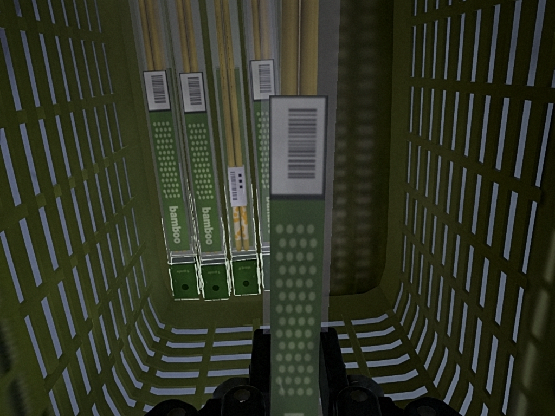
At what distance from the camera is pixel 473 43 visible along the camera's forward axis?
0.888 feet

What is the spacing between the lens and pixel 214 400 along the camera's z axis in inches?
5.52

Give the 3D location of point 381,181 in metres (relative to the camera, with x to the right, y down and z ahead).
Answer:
(0.098, -0.025, 0.425)

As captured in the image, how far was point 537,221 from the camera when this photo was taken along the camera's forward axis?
9.00 inches

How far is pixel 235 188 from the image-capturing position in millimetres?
402

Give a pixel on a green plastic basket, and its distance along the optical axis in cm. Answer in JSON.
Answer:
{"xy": [386, 110], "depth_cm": 40.3}

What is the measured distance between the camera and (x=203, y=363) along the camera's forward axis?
39.5 cm

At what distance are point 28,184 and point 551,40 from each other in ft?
0.89

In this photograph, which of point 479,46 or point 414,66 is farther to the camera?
point 414,66

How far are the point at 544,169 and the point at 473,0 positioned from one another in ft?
0.36

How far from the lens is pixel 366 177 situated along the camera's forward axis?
424mm

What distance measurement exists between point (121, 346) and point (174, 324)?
84 mm

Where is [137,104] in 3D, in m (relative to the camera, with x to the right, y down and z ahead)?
(-0.122, -0.090, 0.397)

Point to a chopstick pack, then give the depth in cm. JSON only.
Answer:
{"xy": [233, 114], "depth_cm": 38.0}

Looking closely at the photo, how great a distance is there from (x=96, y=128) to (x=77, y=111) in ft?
0.09

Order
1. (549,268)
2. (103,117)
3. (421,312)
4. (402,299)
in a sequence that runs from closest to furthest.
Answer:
1. (549,268)
2. (103,117)
3. (421,312)
4. (402,299)

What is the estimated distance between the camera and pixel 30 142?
0.25 m

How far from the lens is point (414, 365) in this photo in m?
0.37

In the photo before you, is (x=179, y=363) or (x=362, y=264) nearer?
(x=179, y=363)
